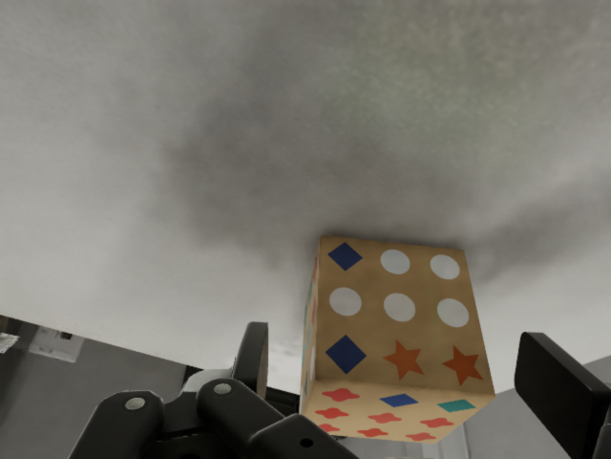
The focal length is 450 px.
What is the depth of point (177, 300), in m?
0.220
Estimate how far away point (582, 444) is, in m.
0.116
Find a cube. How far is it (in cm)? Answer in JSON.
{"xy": [370, 360], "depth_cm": 14.3}
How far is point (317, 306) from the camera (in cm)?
15.5
